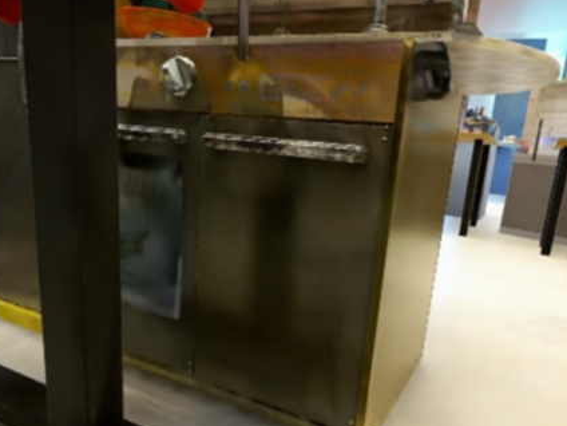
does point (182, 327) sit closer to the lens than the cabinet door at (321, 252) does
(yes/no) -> No
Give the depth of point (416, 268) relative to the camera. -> The camera is 720 mm from point (416, 268).
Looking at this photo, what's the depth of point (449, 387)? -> Point (449, 387) sits about 806 mm away.
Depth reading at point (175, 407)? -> 708 mm or so.
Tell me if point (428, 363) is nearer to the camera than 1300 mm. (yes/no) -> Yes
